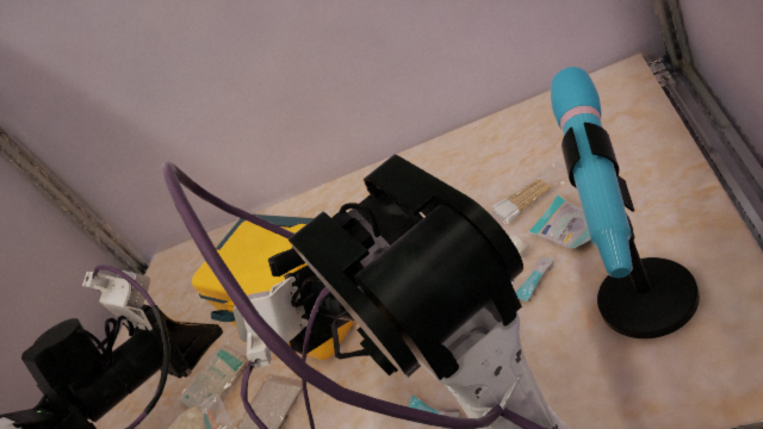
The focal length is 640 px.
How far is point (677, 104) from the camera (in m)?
0.992
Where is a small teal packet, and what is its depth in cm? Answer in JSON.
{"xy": [520, 293], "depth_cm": 84.9}
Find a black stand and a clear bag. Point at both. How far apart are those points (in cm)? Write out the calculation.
Black stand: at (663, 292), depth ≈ 72.5 cm
Clear bag: at (223, 365), depth ≈ 104.2 cm
Offset in the image plane ≈ 59.9 cm
Depth offset = 104.2 − 72.5 = 31.7 cm
Straight-line distance = √(offset in the image plane² + depth offset²) = √(59.9² + 31.7²) = 67.8 cm
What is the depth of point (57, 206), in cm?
135.1
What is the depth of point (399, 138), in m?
1.253
